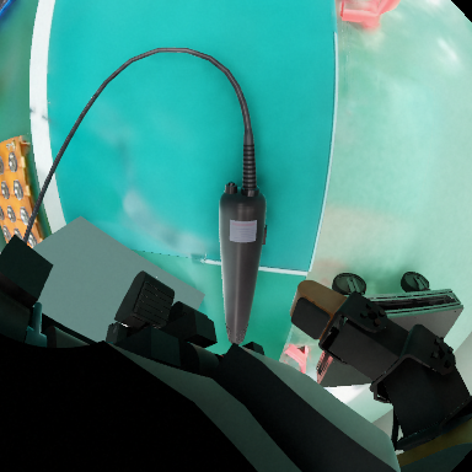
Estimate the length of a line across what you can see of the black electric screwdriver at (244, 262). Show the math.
True size ≈ 3.1 cm
Edges: (221, 262), (259, 262)
Apparent size = 259 - 221 = 38 px
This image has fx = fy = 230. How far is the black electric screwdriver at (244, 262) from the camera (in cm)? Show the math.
Distance = focal length × true size / apparent size = 230 × 3.1 / 38 = 18.8 cm
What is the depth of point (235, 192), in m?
0.16
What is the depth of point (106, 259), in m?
0.21
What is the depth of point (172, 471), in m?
0.01
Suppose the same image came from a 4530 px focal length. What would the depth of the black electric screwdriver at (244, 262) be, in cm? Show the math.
Distance = focal length × true size / apparent size = 4530 × 3.1 / 38 = 369.6 cm
